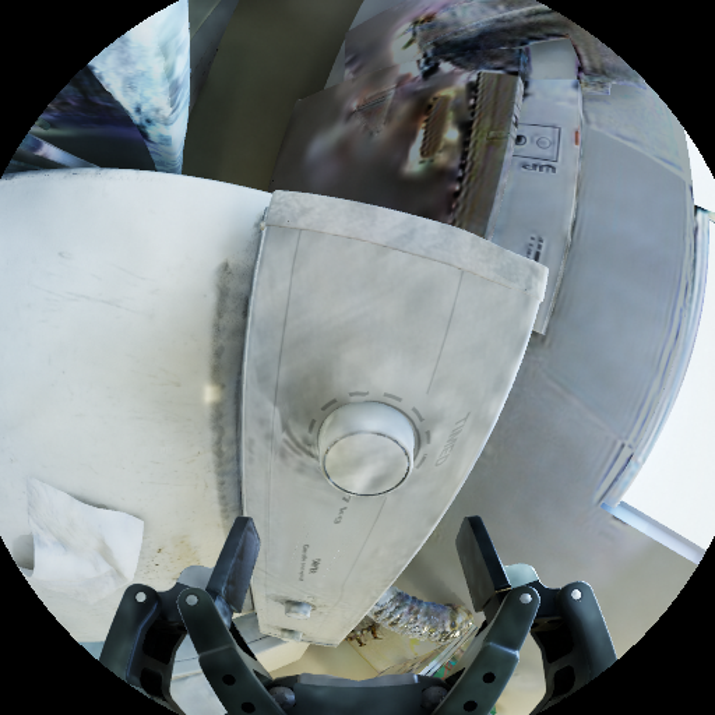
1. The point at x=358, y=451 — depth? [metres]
0.144m.
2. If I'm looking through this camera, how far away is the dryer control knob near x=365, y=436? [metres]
0.141m.
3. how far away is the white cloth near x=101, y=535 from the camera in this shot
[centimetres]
14.3cm.
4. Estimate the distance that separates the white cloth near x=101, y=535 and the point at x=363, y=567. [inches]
10.8in.
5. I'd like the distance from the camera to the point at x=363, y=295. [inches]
5.6in.
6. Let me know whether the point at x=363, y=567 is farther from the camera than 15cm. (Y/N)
Y.
